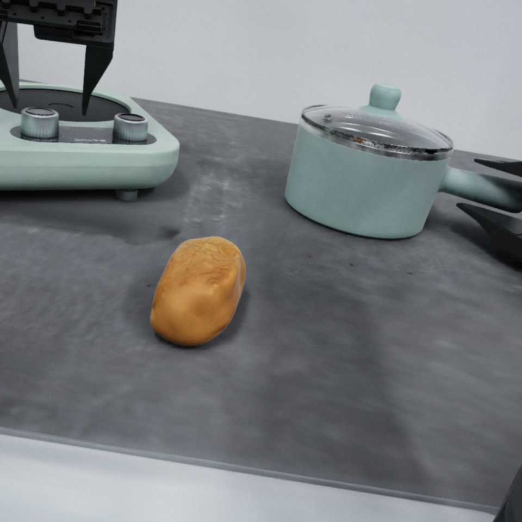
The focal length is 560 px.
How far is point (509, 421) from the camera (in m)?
0.337
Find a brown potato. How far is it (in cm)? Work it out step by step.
Position in the image: (191, 279)
Opposite edges: (161, 277), (237, 304)
Apparent size = sqrt((237 - 161)**2 + (304 - 277)**2) = 81 px
Real size ~ 5.3 cm
Depth = focal length * real size / apparent size = 560 * 5.3 / 81 = 36.6 cm
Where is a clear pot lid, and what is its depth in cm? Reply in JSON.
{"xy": [373, 128], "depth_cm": 52.9}
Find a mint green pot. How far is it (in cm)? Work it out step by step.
Position in the image: (358, 191)
Opposite edges: (397, 240), (415, 153)
Apparent size = sqrt((415 - 397)**2 + (240 - 153)**2) = 89 px
Real size ~ 9.0 cm
Depth = focal length * real size / apparent size = 560 * 9.0 / 89 = 56.6 cm
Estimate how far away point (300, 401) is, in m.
0.324
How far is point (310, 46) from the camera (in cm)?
92.0
